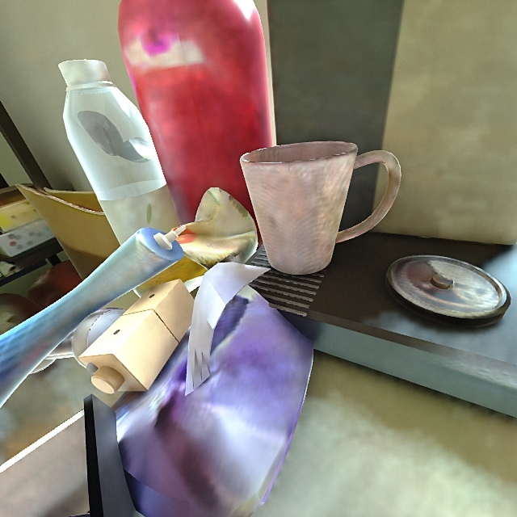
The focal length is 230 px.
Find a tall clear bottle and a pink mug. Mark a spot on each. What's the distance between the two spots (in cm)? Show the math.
Tall clear bottle: pixel (106, 121), depth ≈ 23.8 cm
Pink mug: pixel (296, 205), depth ≈ 18.5 cm
Offset across the image ≈ 21.0 cm
Depth offset = 23.8 − 18.5 = 5.3 cm
Distance = √(offset across the image² + depth offset²) = √(21.0² + 5.3²) = 21.7 cm
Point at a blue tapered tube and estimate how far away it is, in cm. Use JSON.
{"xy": [52, 328], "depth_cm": 17.1}
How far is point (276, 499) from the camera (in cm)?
14.0
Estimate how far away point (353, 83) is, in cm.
22.7
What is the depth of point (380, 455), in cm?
15.2
